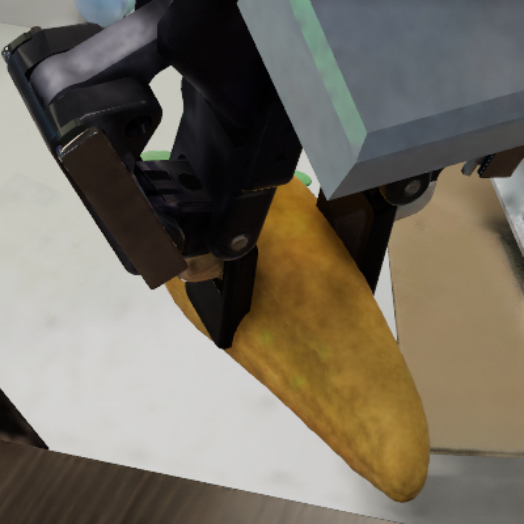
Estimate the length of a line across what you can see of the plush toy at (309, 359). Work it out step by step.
Actual size ~ 3.2 cm
Endpoints: (263, 384), (385, 318)
Size in pixels = sqrt((385 - 263)**2 + (384 - 318)**2) = 139 px
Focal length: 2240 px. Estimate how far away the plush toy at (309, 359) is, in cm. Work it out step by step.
Distance from the camera = focal length * actual size / size in pixels = 2240 * 3.2 / 139 = 51.6 cm
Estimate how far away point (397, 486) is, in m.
0.487
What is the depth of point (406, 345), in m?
1.639
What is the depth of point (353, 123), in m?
0.336
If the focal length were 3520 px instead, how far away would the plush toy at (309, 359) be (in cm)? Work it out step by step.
Distance from the camera = focal length * actual size / size in pixels = 3520 * 3.2 / 139 = 81.0 cm
